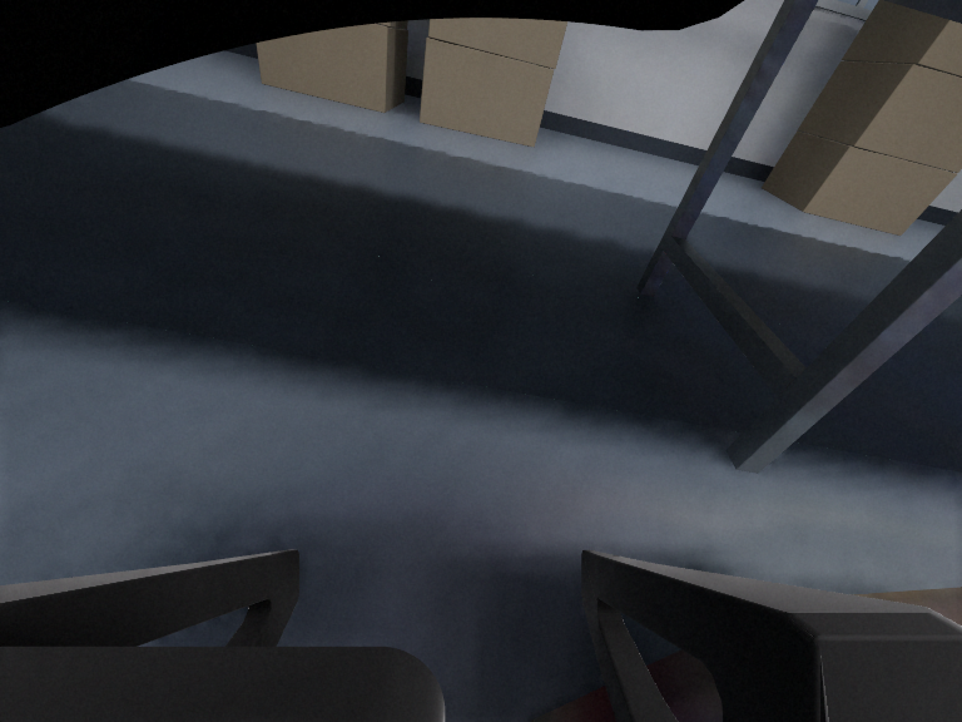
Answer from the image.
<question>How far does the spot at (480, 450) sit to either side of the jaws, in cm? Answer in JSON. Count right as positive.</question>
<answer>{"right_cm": 1.1}</answer>
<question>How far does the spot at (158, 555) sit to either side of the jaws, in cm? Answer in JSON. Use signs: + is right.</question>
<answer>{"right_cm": -30.6}</answer>
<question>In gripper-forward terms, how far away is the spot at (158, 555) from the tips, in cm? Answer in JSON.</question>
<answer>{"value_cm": 26.9}</answer>
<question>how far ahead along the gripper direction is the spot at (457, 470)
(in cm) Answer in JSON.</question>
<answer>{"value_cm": 41.0}</answer>
